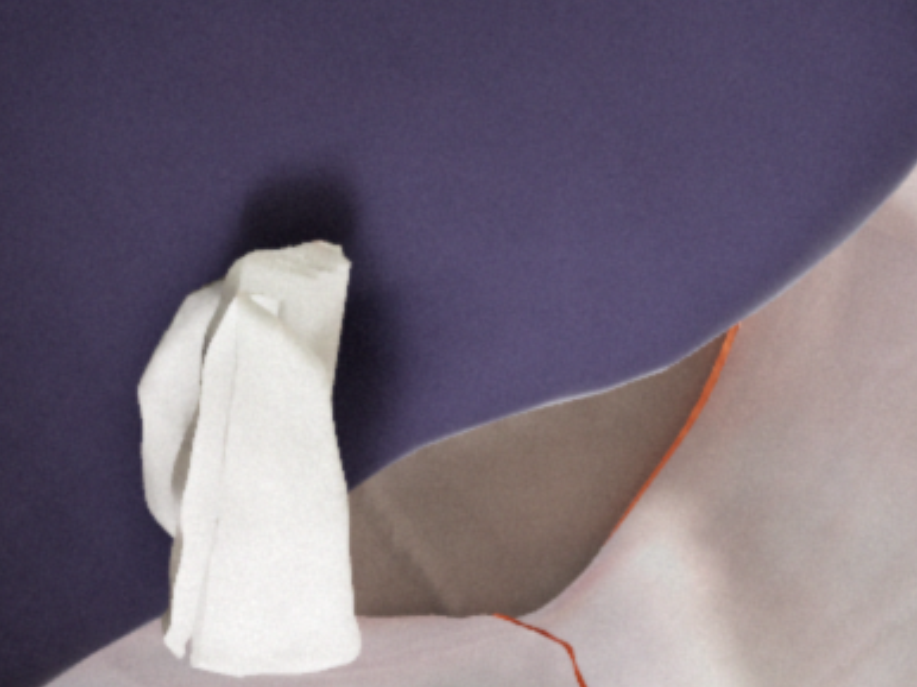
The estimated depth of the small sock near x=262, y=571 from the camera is 30.4 centimeters.
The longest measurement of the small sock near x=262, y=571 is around 8.0 centimeters.
